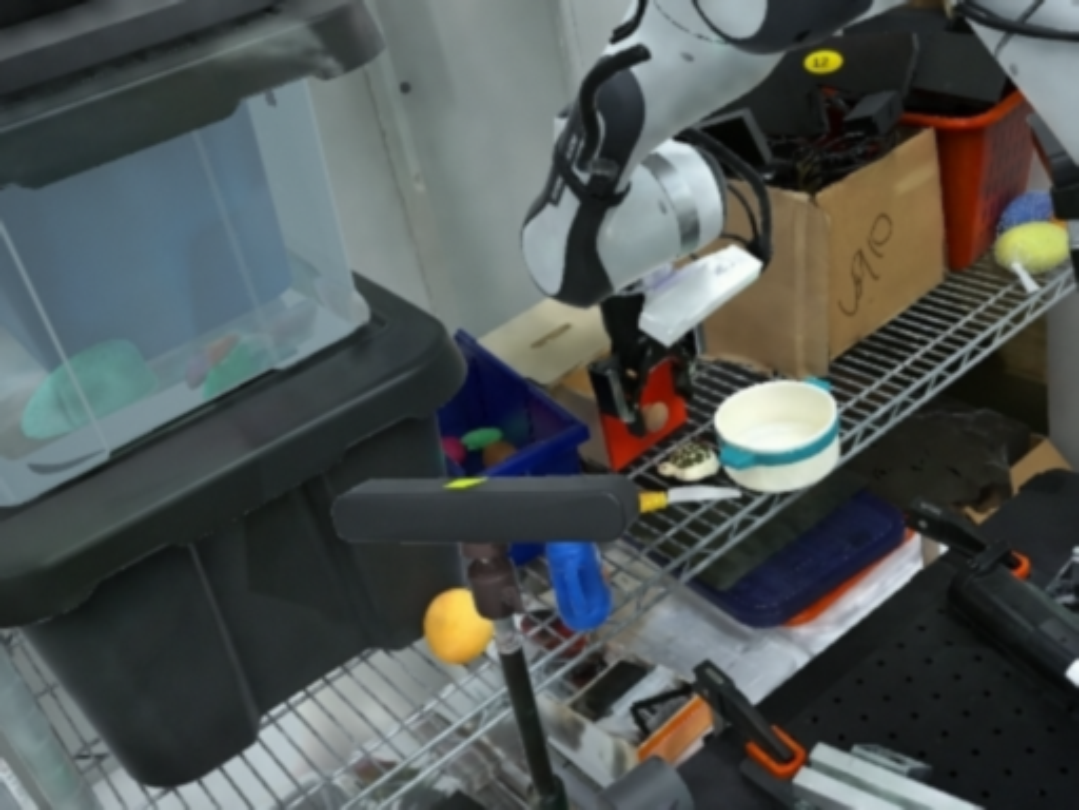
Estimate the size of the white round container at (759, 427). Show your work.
True span ≈ 12.2 cm
Edges: (716, 442), (838, 430)
Span in pixels = √((838 - 716)² + (442 - 430)²) = 123 px
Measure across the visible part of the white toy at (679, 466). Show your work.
True span ≈ 6.0 cm
Edges: (661, 474), (714, 453)
Span in pixels = √((714 - 661)² + (474 - 453)²) = 57 px
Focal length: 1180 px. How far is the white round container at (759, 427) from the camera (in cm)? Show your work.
Distance = focal length × true span / span in pixels = 1180 × 12.2 / 123 = 117.0 cm
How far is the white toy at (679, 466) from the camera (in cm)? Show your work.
Distance = focal length × true span / span in pixels = 1180 × 6.0 / 57 = 124.2 cm
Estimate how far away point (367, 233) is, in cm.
204.8
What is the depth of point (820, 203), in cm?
127.6
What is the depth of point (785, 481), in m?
1.175
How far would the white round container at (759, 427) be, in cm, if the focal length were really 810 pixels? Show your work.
Distance = focal length × true span / span in pixels = 810 × 12.2 / 123 = 80.3 cm
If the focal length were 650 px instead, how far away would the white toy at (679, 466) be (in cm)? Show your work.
Distance = focal length × true span / span in pixels = 650 × 6.0 / 57 = 68.4 cm
